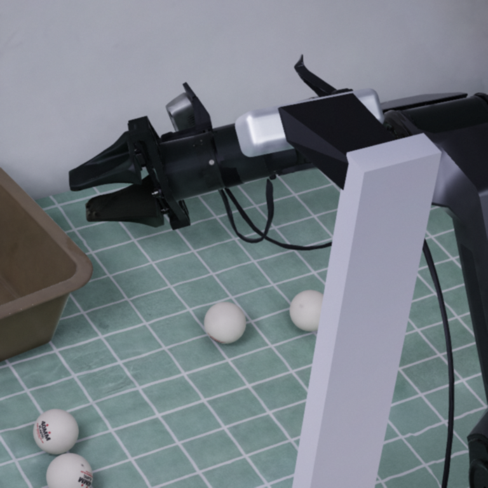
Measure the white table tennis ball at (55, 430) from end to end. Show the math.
True span ≈ 4.0 cm
Edge pixels: (55, 409), (55, 454)
Apparent span = 454 - 409 = 45 px
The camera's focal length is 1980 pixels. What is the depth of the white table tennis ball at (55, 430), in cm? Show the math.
Distance = focal length * true span / apparent span = 1980 * 4.0 / 45 = 176.0 cm
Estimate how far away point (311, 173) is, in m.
2.130
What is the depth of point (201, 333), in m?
1.913
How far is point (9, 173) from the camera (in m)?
2.018
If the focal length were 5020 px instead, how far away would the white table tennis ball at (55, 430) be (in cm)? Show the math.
Distance = focal length * true span / apparent span = 5020 * 4.0 / 45 = 446.2 cm
